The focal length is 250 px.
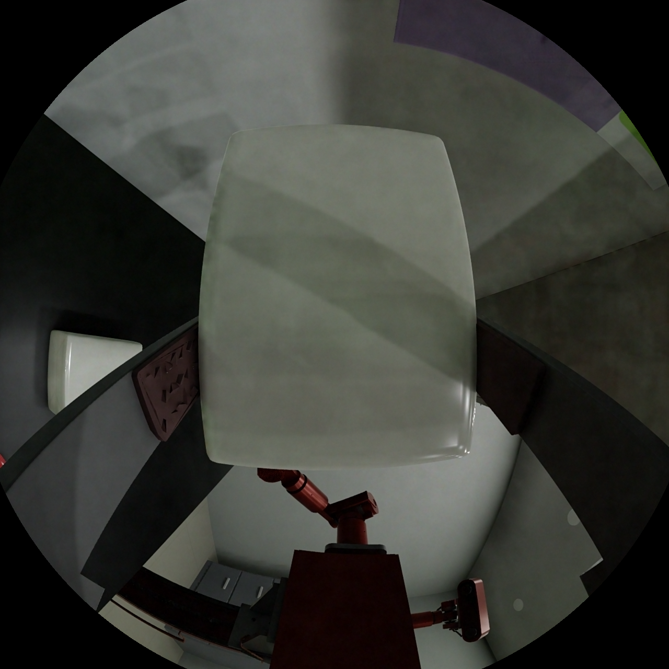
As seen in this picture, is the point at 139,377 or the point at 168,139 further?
the point at 168,139

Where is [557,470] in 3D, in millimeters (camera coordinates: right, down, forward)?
(47, 28, 32)

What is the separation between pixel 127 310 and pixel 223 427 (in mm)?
329

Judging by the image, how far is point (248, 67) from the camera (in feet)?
0.315

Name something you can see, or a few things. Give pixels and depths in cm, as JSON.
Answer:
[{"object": "white rounded block", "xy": [364, 319], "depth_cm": 6.6}]

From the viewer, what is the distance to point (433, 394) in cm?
6.6

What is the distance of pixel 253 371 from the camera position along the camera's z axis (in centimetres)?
6.5

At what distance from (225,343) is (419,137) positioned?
99mm

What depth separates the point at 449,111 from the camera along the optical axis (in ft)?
0.408

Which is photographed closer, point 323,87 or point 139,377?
point 139,377

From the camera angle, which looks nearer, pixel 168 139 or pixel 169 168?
pixel 168 139

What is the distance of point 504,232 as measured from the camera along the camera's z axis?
11.38 inches

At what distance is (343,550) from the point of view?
41.9cm

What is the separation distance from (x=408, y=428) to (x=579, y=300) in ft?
1.602

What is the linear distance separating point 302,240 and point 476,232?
35.4 centimetres

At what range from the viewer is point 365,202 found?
0.068 meters

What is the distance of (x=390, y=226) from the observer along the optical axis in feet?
0.223

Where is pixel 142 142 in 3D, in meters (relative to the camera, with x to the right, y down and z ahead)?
(-0.196, -0.197, 0.150)
